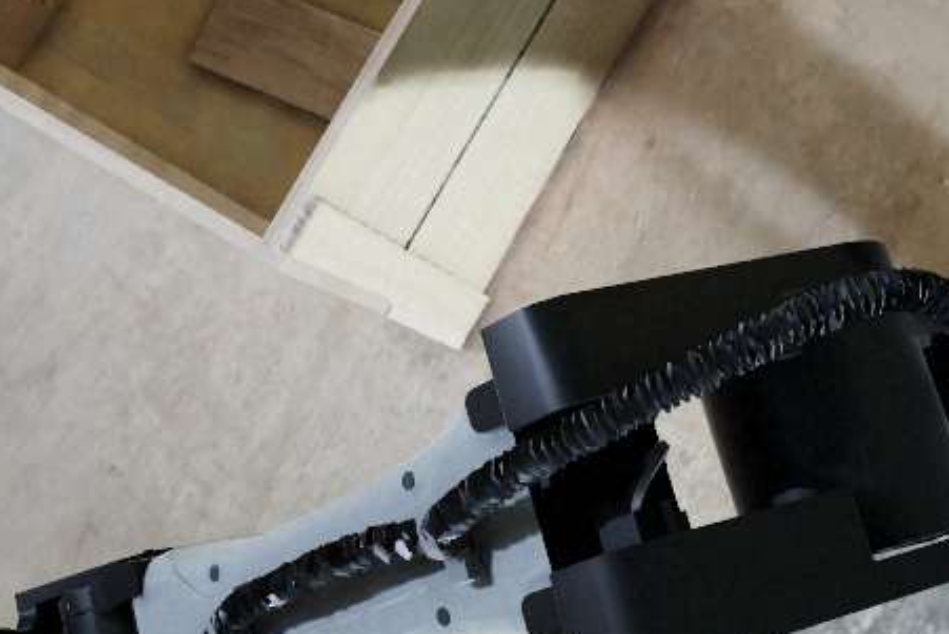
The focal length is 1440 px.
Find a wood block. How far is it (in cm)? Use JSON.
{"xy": [291, 72], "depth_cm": 83.4}
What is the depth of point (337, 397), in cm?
80.1
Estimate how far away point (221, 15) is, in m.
0.851
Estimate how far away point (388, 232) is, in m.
0.654
